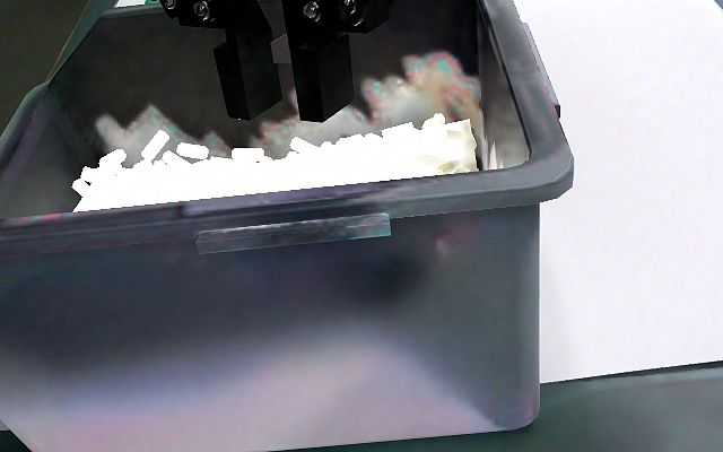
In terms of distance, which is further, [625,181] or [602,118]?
[602,118]

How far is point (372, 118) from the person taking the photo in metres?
0.334

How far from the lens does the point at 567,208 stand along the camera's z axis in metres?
0.336

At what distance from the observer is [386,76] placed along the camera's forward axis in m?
0.326

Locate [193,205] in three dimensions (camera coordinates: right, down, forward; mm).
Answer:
(-35, -4, 213)

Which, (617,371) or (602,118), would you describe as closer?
(617,371)

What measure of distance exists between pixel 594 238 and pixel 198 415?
0.141 meters

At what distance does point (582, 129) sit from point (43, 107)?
0.193 metres

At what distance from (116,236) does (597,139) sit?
214mm

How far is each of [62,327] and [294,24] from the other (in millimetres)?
89

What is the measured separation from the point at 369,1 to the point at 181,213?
0.221 ft

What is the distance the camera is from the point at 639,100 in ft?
1.293

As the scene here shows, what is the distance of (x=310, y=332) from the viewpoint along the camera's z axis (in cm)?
23.4

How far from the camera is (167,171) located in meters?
0.323

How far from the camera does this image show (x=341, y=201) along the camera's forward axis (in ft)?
0.681

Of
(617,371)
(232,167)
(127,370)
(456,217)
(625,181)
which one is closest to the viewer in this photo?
(456,217)

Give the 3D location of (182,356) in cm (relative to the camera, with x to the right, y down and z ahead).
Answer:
(-4.2, 3.1, 23.7)

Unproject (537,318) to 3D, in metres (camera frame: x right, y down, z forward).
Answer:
(0.041, 0.021, 0.236)

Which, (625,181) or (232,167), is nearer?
(232,167)

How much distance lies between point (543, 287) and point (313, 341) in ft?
0.308

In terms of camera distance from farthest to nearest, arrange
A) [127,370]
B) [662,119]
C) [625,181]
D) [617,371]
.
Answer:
[662,119] > [625,181] > [617,371] > [127,370]

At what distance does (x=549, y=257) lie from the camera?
315 millimetres

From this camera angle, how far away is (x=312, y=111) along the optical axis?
0.822ft
